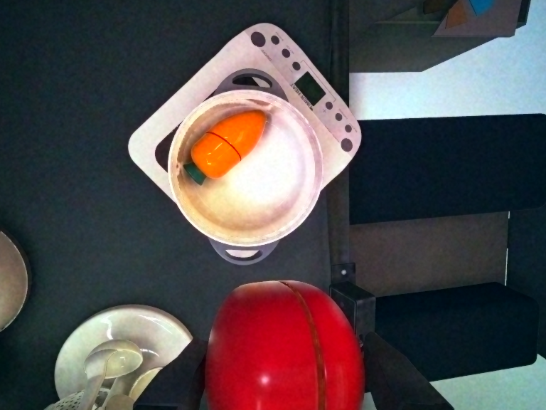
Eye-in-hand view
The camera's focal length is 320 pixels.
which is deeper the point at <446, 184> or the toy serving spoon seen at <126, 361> The point at <446, 184>.
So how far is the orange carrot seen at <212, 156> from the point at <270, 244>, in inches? 3.3 inches.
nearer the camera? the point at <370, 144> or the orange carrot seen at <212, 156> The orange carrot seen at <212, 156>.
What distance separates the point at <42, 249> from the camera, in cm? 31.1 centimetres.
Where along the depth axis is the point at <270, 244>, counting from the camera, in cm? 25.8 centimetres.
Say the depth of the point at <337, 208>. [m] 0.354 metres.
